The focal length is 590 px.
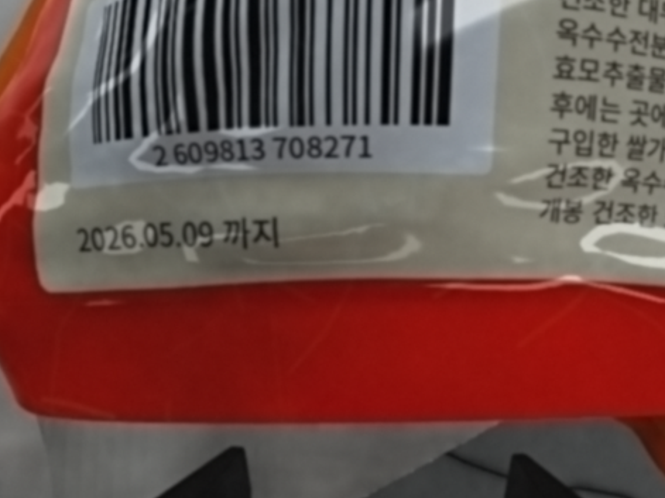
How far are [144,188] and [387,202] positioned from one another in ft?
0.089

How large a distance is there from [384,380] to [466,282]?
0.014 m

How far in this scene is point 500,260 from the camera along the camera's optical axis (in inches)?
2.47

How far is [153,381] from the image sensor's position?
6.4cm

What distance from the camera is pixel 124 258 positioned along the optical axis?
66 millimetres

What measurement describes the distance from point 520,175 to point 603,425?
80.5 cm

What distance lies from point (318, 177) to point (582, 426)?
805mm

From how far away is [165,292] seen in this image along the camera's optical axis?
2.59 inches

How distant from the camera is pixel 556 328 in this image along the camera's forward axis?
0.202 feet

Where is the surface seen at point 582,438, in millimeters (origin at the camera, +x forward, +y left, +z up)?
(740, -347, -261)

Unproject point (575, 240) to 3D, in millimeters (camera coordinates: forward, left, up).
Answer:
(62, -27, 1)

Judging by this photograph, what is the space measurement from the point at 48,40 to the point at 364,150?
0.048 metres

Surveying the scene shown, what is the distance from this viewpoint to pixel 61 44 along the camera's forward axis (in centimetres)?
6.9

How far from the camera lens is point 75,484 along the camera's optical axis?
0.145 metres

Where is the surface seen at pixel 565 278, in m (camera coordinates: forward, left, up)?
(0.063, -0.026, -0.003)

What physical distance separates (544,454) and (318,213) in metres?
0.804

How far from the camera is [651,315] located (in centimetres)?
6.1

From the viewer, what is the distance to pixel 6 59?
0.436 feet
